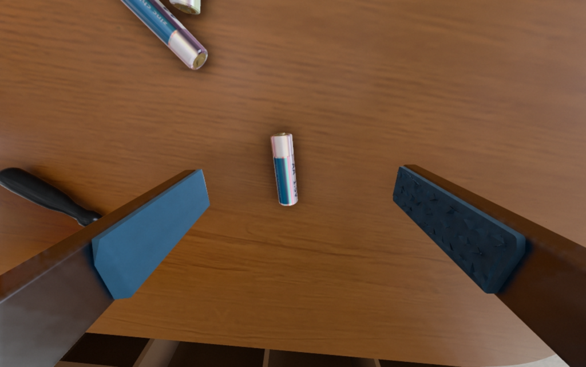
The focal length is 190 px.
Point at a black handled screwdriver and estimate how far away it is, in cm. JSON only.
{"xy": [53, 194], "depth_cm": 14.0}
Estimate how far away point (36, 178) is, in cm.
14.0
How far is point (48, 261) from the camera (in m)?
0.039
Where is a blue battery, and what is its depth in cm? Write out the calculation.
Location: (279, 149)
Edges: (280, 132), (287, 205)
Size in pixels = sqrt((287 - 280)**2 + (205 - 132)**2) = 73 px
Actual size ~ 5.0 cm
Distance from the camera = focal length * actual size / size in pixels = 190 * 5.0 / 73 = 13.0 cm
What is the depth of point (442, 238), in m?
0.063
